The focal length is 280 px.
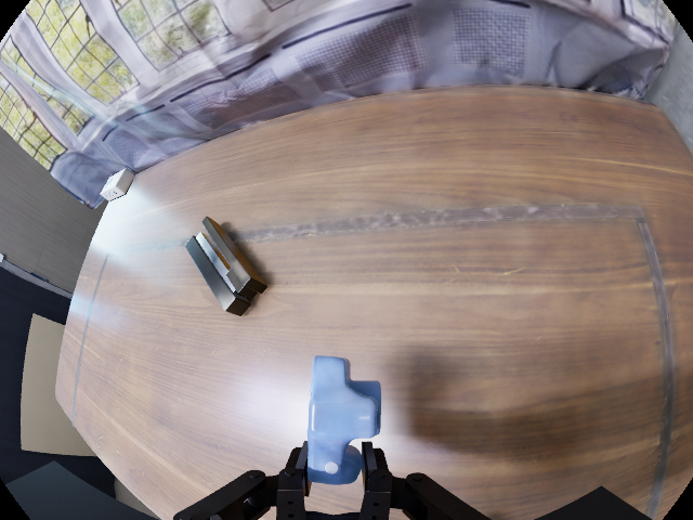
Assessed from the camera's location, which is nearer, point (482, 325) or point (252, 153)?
point (482, 325)

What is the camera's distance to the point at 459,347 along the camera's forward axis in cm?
23.7

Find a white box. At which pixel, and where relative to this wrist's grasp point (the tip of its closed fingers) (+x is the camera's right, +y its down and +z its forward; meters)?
(125, 176), offset (-0.653, -0.378, 0.479)

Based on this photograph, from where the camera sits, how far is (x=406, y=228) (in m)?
0.30

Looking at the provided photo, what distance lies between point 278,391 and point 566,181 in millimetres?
414

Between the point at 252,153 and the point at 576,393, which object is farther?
the point at 252,153

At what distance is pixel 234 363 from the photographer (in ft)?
1.00

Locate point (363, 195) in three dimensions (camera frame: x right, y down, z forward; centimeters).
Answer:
(2.1, -8.0, 34.3)

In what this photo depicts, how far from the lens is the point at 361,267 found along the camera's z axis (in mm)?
304

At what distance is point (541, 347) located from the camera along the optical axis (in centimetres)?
20.9

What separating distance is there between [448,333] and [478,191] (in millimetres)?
165

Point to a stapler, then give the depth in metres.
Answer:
(246, 282), 0.302 metres

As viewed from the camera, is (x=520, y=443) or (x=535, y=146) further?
(x=535, y=146)

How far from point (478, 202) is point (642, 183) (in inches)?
10.28

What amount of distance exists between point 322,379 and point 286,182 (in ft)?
1.05

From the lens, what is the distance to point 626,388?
0.509ft

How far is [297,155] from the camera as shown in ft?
1.37

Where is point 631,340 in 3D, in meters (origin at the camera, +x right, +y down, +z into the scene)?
(0.287, 0.081, 0.170)

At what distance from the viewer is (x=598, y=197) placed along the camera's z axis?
0.24 metres
